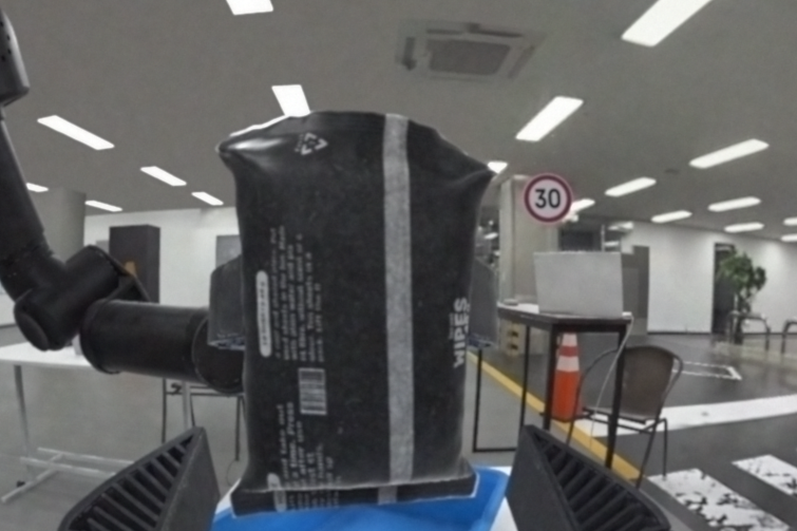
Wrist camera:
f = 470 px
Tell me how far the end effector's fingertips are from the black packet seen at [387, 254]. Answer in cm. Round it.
5cm
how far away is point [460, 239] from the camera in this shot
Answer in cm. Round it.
13cm
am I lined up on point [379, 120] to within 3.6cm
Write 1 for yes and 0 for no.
0
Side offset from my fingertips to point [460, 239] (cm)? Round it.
right: 3cm
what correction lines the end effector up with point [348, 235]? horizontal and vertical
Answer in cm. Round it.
left: 0cm, then up: 5cm
